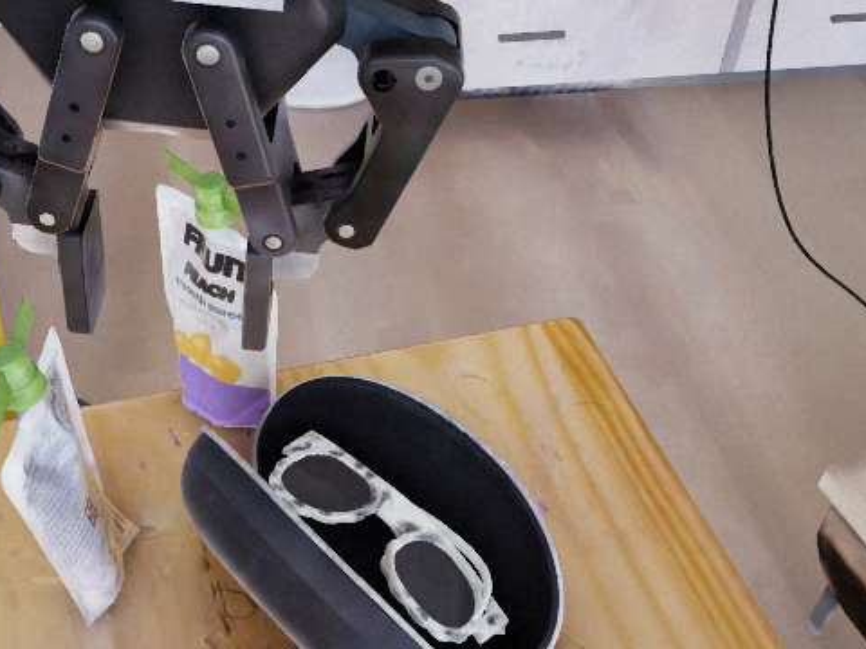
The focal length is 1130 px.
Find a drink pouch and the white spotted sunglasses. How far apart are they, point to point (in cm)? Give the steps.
Drink pouch: at (44, 444), depth ≈ 41.9 cm
White spotted sunglasses: at (325, 478), depth ≈ 48.5 cm
Offset across the image ≈ 10.7 cm
Depth offset = 48.5 − 41.9 = 6.6 cm
Total distance = √(offset across the image² + depth offset²) = √(10.7² + 6.6²) = 12.6 cm
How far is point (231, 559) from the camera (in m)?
0.426
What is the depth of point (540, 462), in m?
0.535
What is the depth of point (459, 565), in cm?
46.5
